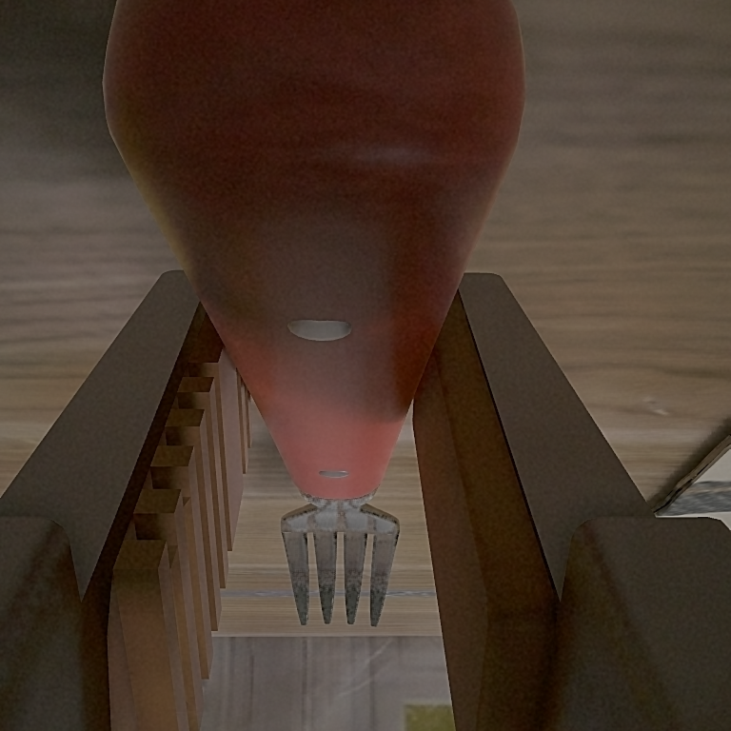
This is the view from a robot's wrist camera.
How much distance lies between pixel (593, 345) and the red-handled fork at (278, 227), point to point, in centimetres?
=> 10.9cm
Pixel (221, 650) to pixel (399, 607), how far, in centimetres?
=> 24.0cm
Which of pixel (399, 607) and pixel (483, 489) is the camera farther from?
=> pixel (399, 607)
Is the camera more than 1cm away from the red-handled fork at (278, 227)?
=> yes
